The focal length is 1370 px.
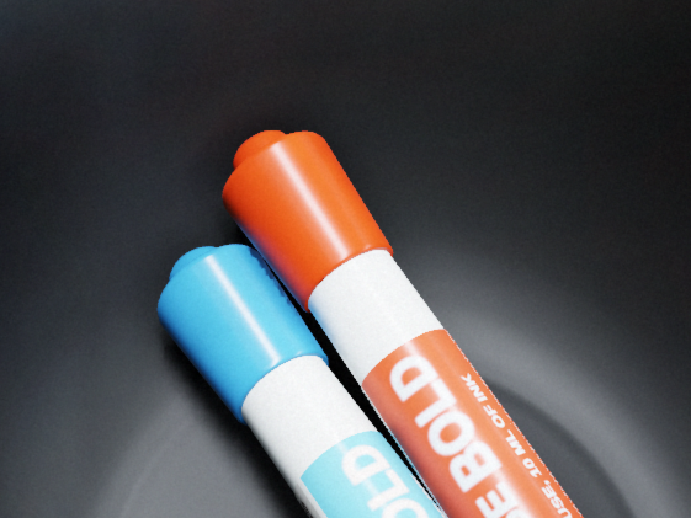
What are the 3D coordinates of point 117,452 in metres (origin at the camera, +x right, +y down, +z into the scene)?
(-0.036, 0.031, 0.217)

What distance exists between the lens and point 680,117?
218mm

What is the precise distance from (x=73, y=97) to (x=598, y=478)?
0.103 meters

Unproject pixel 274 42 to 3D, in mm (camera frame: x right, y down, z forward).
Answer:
(-11, -35, 219)

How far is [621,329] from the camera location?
23.1 cm

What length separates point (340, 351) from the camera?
208 mm

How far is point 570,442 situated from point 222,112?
79 millimetres

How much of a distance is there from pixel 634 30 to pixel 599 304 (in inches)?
1.87

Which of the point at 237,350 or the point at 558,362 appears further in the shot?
the point at 558,362

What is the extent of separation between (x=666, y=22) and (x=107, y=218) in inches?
3.66

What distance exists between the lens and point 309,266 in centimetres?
20.8

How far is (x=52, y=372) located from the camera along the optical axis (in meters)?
0.215

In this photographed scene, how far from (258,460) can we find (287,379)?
0.074 ft

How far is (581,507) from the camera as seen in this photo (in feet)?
0.722

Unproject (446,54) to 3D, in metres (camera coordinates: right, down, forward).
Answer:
(0.017, -0.033, 0.224)

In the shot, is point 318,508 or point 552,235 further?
point 552,235

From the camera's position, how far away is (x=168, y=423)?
222 mm

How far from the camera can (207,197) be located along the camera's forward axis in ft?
0.749

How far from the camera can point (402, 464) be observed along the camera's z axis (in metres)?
0.199

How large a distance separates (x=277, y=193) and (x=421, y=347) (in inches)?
1.30
